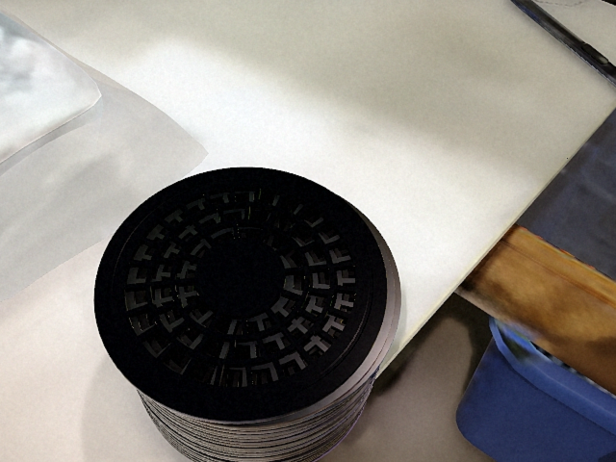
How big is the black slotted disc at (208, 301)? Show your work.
True size ≈ 9.9 cm
Edge pixels: (96, 324), (384, 266)
Size in pixels = √((384 - 96)² + (324 - 266)²) = 294 px
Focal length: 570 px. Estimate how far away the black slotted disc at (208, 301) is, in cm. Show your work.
Depth = focal length · true size / size in pixels = 570 · 9.9 / 294 = 19.2 cm
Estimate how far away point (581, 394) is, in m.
0.375
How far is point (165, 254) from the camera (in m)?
0.203
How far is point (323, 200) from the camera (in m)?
0.212
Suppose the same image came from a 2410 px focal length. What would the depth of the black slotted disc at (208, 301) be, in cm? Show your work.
Depth = focal length · true size / size in pixels = 2410 · 9.9 / 294 = 81.2 cm
